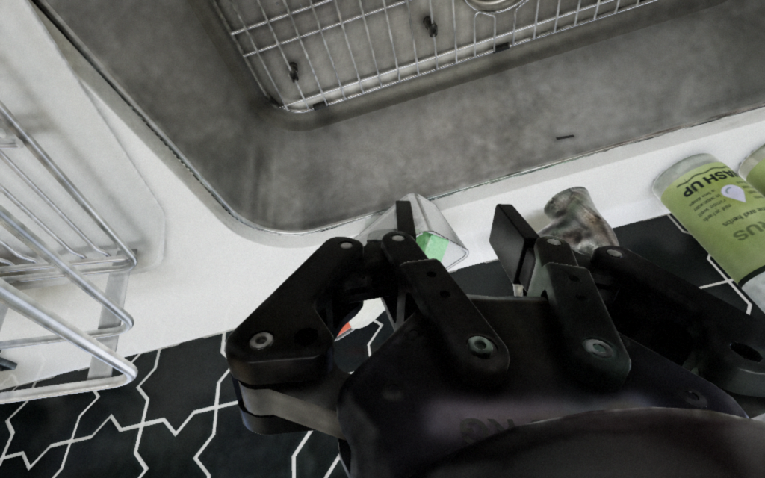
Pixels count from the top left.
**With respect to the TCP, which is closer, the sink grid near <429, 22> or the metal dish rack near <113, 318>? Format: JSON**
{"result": "metal dish rack"}

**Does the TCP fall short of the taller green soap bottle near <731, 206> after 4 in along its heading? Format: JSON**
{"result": true}

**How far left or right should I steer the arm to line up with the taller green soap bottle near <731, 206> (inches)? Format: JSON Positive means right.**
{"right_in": 11.8}

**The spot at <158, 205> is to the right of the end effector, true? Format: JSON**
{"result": false}

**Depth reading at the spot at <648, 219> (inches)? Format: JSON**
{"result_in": 18.0}

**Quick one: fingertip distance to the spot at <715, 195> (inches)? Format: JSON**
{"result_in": 13.5}

